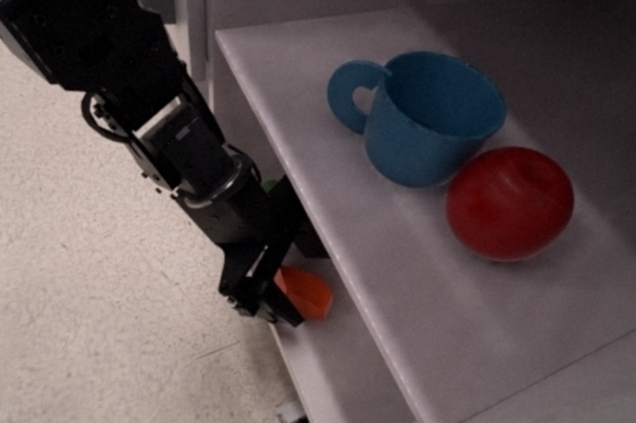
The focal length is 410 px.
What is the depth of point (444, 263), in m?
0.179
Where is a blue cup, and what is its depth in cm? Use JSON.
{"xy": [412, 111], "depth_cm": 21.4}
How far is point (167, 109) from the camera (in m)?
0.564
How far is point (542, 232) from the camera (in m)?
0.152
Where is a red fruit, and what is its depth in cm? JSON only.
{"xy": [486, 198], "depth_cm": 15.5}
